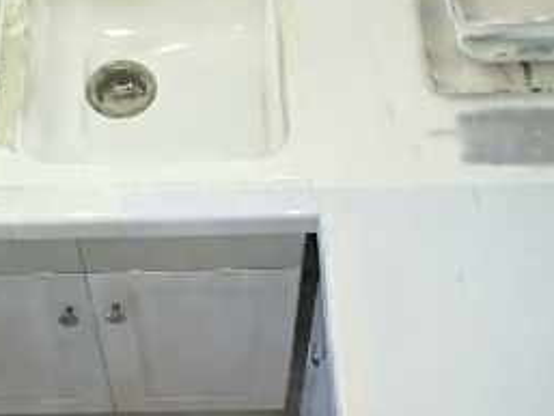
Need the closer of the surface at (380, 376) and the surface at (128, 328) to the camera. The surface at (380, 376).
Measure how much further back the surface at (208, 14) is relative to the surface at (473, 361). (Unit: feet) 1.5 feet.
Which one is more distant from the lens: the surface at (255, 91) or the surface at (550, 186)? The surface at (255, 91).
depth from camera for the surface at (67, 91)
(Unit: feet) 6.3 feet.
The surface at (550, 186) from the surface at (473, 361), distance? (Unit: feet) 0.9 feet.
